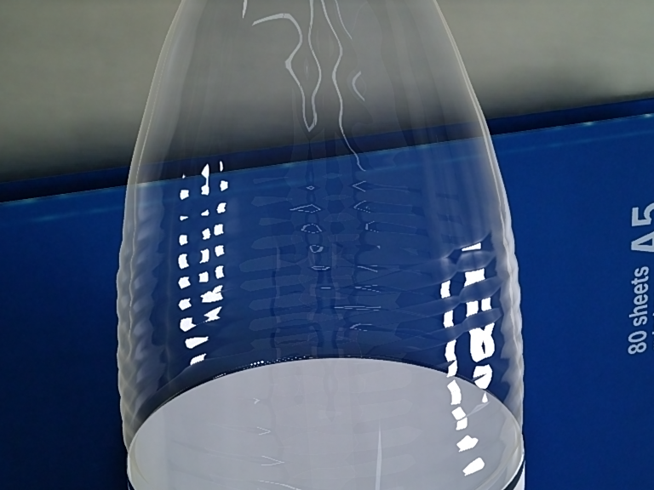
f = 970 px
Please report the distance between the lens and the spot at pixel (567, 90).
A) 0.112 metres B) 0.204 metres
B

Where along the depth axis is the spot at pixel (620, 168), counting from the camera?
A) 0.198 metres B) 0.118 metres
A

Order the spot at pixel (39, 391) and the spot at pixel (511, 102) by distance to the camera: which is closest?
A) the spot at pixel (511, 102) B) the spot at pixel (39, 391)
B

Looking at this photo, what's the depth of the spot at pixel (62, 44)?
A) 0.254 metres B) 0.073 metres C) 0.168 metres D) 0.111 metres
C

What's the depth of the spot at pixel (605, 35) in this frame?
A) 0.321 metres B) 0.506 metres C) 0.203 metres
C

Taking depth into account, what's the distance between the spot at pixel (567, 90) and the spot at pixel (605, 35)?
0.014 metres

